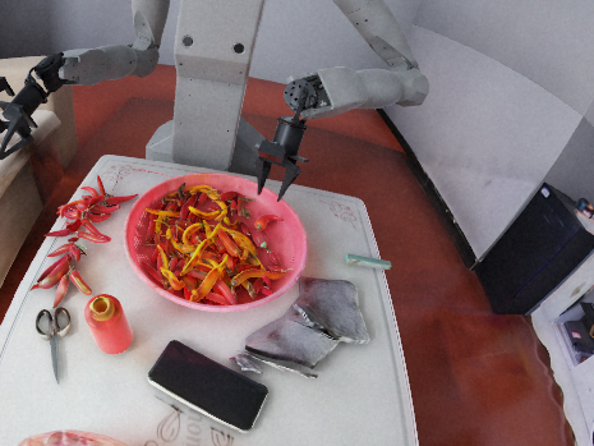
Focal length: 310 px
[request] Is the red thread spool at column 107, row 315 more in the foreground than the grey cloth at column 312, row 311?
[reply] yes
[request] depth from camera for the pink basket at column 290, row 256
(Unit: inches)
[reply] 24.8 in
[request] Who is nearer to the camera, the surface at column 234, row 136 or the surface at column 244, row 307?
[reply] the surface at column 244, row 307
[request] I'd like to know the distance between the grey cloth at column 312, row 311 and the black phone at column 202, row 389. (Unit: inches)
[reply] 9.2 in
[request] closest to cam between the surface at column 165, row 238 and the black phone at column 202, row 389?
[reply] the black phone at column 202, row 389
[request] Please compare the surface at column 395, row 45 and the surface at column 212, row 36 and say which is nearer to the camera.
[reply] the surface at column 212, row 36
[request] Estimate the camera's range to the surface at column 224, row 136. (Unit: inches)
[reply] 33.0 in
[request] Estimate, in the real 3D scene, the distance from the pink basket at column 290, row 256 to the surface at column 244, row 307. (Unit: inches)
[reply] 7.2 in
